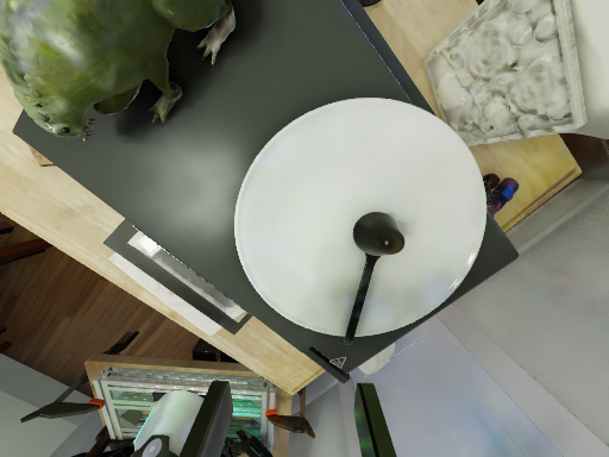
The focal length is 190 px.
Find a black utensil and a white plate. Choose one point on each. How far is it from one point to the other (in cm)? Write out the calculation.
Black utensil: pixel (369, 231), depth ≈ 12.6 cm
White plate: pixel (435, 183), depth ≈ 12.9 cm
Difference in the image plane ≈ 5.8 cm
Depth difference = 12.9 - 12.6 = 0.3 cm
Straight-line distance = sqrt(difference in the image plane^2 + depth difference^2) = sqrt(5.8^2 + 0.3^2) = 5.8 cm
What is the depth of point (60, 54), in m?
0.075
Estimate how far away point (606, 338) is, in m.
0.755
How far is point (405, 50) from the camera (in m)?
0.284
